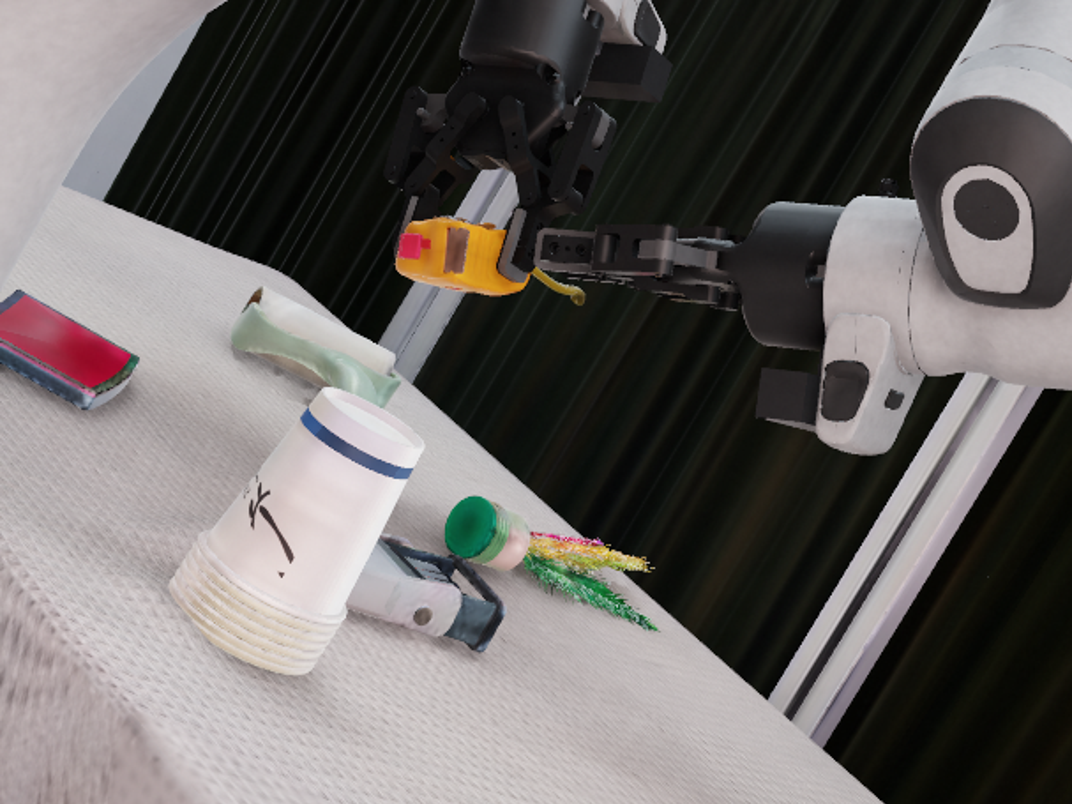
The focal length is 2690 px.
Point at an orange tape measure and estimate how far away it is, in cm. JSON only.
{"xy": [458, 269], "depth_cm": 147.2}
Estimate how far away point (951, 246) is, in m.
1.273
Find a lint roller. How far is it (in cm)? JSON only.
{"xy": [339, 348], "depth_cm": 173.0}
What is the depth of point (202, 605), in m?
1.176
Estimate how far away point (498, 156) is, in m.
1.524
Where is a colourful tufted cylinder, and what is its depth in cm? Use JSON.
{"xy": [474, 529], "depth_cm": 154.1}
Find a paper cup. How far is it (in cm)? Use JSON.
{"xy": [288, 546], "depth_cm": 117.0}
